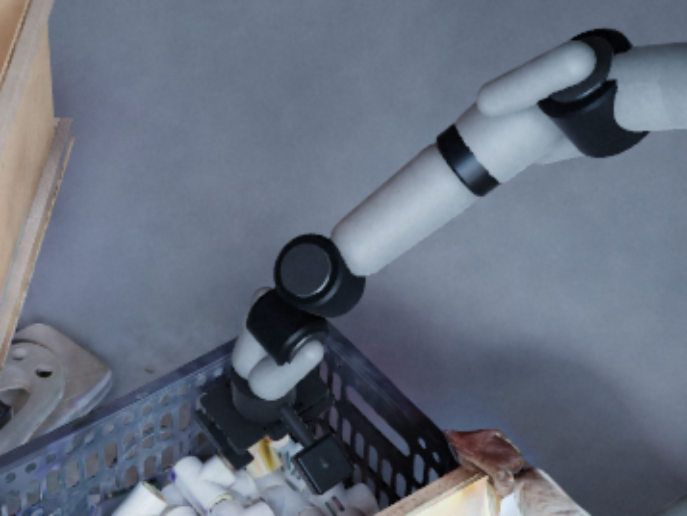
Give the depth of the point at x=43, y=230 relative to the camera. Roughly is fine. Answer in a sentence.
The point at x=43, y=230 sits 7 ft from the camera.

Give the depth of the point at x=276, y=361 relative to the camera. Roughly is fine. Answer in a sentence.
The point at x=276, y=361 sits 6 ft from the camera.

Give the depth of the point at x=349, y=511 relative to the camera. Roughly is fine. Answer in a sentence.
The point at x=349, y=511 sits 7 ft from the camera.

Give the depth of the point at x=308, y=457 relative to the camera. Roughly is fine. Answer in a sentence.
The point at x=308, y=457 sits 6 ft from the camera.

Give the depth of the point at x=347, y=351 relative to the camera. Roughly is fine. Answer in a sentence.
The point at x=347, y=351 sits 7 ft from the camera.

